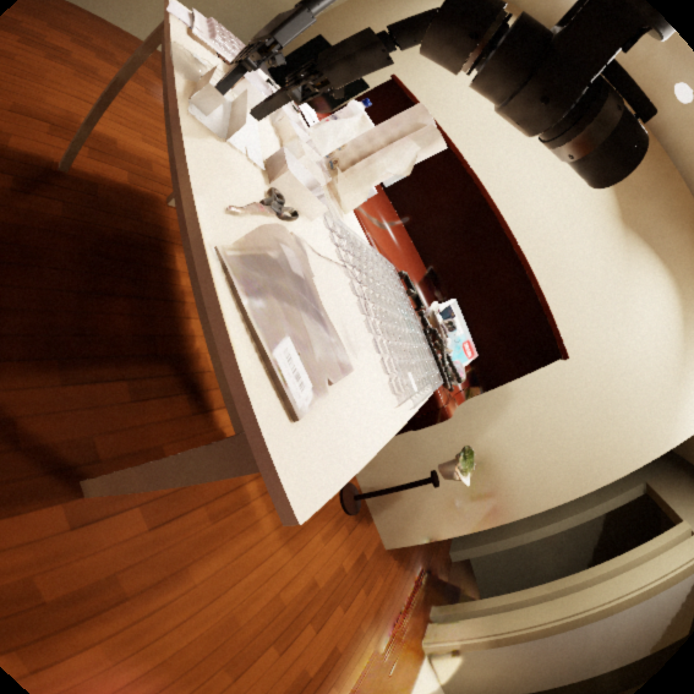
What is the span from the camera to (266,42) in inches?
13.58

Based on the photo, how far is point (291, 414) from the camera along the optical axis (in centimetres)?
28.1

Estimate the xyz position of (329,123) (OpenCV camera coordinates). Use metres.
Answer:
(-0.046, -0.707, 0.838)

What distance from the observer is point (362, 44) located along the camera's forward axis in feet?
0.956

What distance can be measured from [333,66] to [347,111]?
2.381 ft

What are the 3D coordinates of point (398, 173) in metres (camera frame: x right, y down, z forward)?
(0.138, -0.451, 0.741)

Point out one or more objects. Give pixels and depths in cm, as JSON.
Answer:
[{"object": "empty clear bag", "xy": [360, 333], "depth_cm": 49.4}, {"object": "off-white roll", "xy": [395, 160], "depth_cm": 74.4}]

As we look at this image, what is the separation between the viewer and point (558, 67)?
94 millimetres

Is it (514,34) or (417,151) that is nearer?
(514,34)

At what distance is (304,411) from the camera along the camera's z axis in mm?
291

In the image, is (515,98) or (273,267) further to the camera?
(273,267)

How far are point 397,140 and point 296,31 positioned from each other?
483 millimetres

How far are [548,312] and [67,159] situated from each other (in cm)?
184.9

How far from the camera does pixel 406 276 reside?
1.023 m

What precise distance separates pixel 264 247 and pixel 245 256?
46 mm

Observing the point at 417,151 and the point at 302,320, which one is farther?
the point at 417,151

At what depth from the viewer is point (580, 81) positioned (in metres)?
0.094

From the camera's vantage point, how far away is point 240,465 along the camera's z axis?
31.1cm
